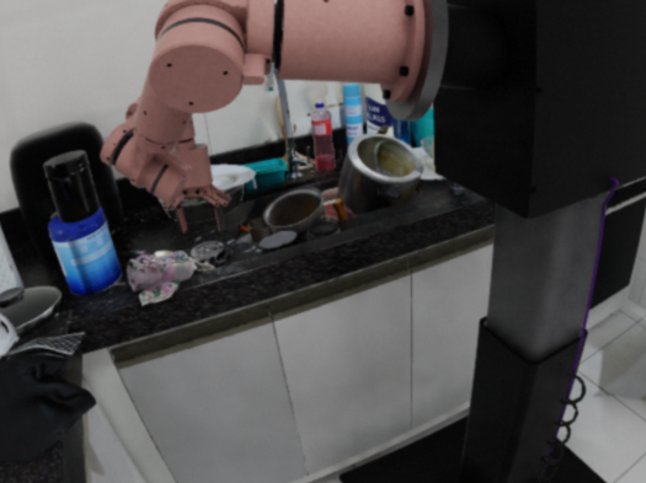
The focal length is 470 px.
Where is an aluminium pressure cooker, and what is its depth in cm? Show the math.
Pixel: (390, 159)
Edges: (339, 179), (420, 156)
Span in pixels = √((420 - 339)² + (179 - 156)²) = 84 px
True span ≈ 22.1 cm
Distance from the camera = focal length × true span / span in pixels = 470 × 22.1 / 84 = 123.7 cm
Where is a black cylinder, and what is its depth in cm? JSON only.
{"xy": [78, 196], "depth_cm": 83.6}
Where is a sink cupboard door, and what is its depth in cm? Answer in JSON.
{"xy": [196, 382], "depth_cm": 99.3}
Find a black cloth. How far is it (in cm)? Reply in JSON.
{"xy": [5, 403], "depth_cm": 54.3}
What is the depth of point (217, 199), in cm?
93.5
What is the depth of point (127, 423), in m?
0.947
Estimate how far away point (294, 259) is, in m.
0.945
